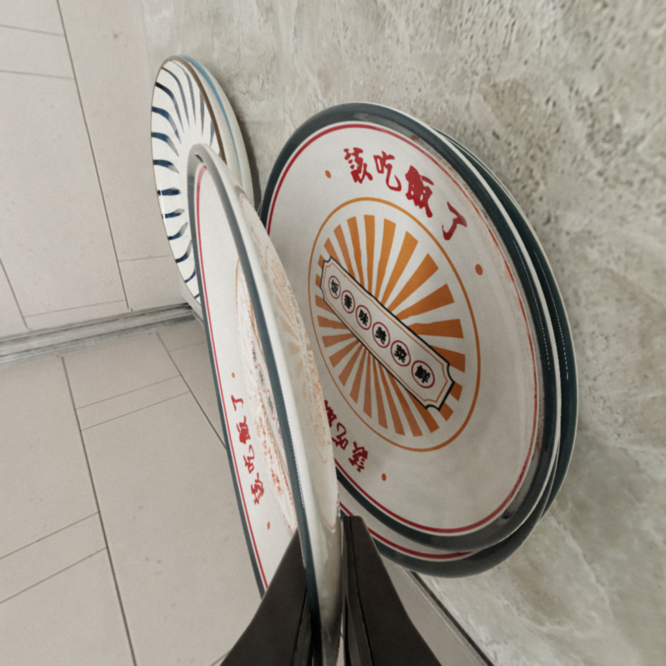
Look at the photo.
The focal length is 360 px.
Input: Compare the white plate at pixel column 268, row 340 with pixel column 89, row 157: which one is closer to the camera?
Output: The white plate at pixel column 268, row 340.
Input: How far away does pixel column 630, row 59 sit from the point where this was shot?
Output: 9.8 cm.
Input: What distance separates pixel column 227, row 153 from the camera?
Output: 23.6 cm.
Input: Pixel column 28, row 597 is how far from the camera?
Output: 26.9 cm.
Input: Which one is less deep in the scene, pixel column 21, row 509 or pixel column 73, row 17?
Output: Pixel column 21, row 509.
